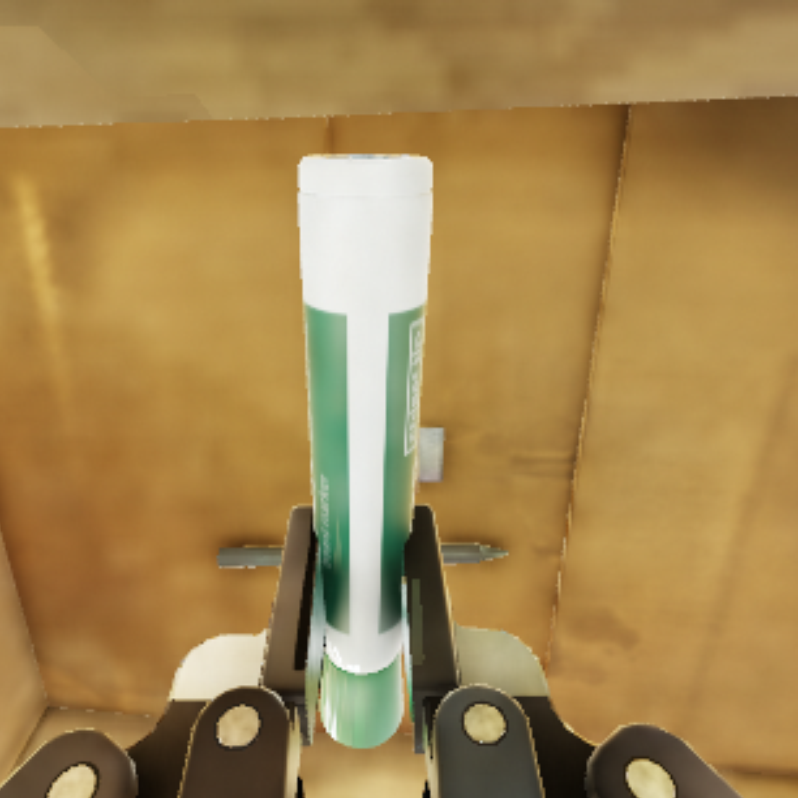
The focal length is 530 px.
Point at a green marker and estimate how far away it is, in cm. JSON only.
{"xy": [363, 238], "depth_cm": 6.4}
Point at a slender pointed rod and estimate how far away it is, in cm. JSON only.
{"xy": [238, 556], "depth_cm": 25.7}
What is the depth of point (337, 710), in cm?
11.1
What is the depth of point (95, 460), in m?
0.255
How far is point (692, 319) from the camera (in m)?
0.219
